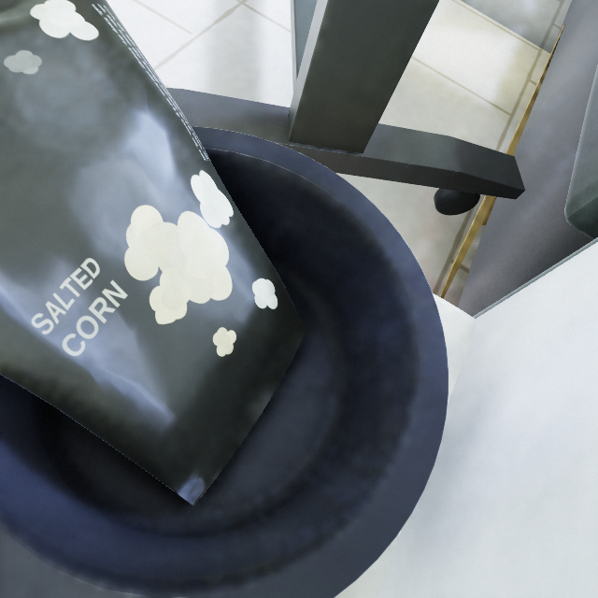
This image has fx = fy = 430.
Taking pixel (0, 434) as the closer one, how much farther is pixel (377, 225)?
4.3 cm.
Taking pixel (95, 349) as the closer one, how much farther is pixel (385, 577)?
3.9 cm.
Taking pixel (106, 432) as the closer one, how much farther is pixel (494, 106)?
79.1 cm.
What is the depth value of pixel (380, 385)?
17.7 cm.
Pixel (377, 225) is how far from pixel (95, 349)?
11.8 cm.
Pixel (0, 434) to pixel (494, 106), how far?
106.2 cm.
